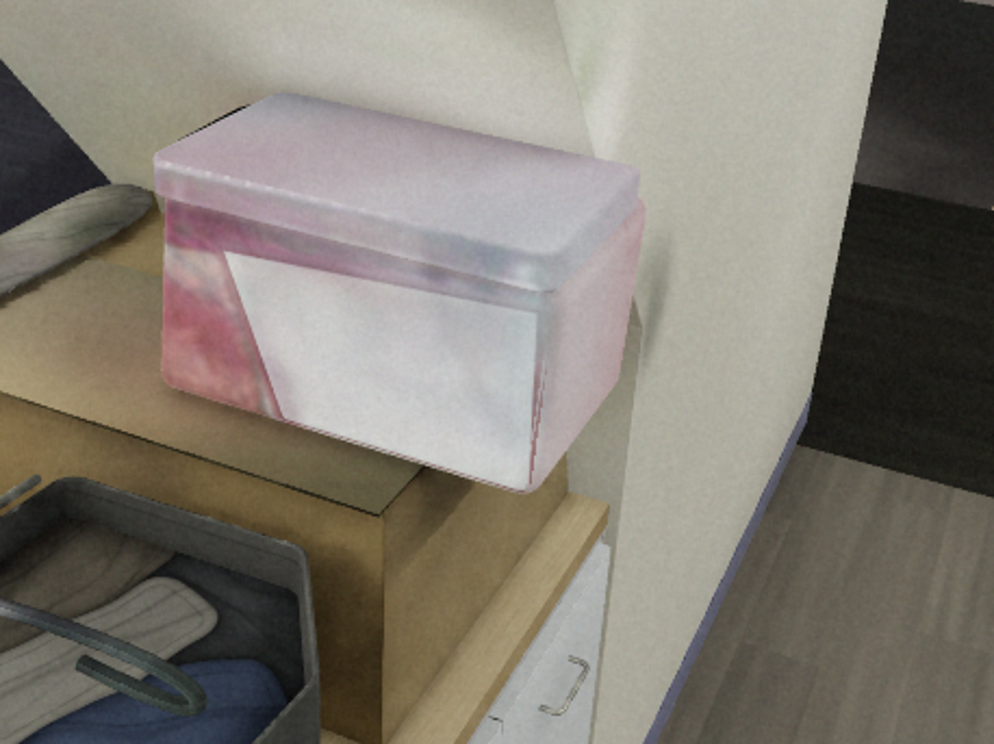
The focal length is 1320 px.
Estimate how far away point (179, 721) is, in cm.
112.8
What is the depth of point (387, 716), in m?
1.421
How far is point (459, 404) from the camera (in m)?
1.268
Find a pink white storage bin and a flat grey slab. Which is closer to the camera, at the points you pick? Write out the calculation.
Pink white storage bin: pixel (467, 380), depth ≈ 125.0 cm
Flat grey slab: pixel (18, 246), depth ≈ 169.3 cm
Comparison: 125.0 < 169.3
Closer to the camera: pink white storage bin
